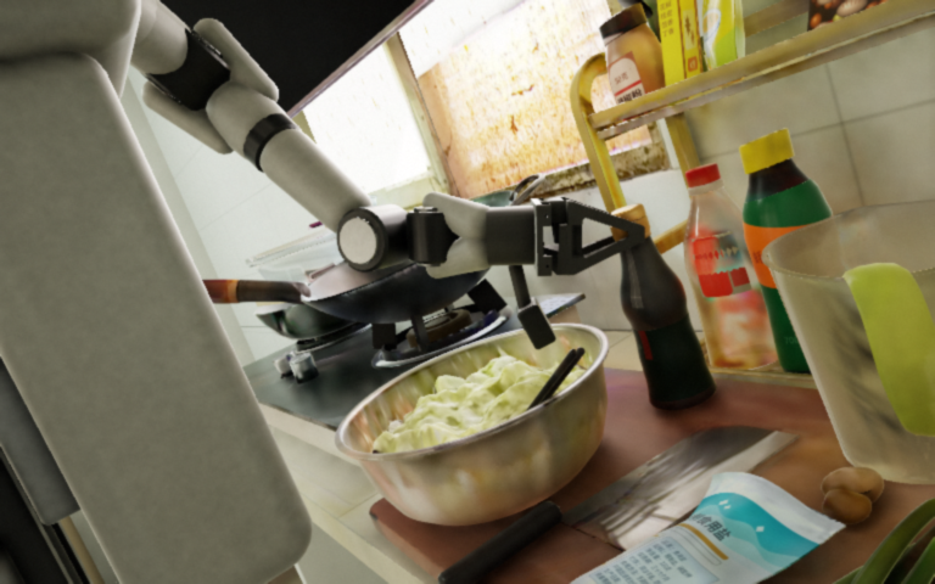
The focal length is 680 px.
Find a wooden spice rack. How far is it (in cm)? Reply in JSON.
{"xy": [605, 129], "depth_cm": 71.5}
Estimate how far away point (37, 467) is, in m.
0.320
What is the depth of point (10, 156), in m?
0.297
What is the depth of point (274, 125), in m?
0.707
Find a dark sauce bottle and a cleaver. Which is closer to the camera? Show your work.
Dark sauce bottle: pixel (665, 338), depth ≈ 64.4 cm
Cleaver: pixel (714, 444), depth ≈ 57.0 cm
Compare the depths: 57.0 < 64.4
Closer: cleaver
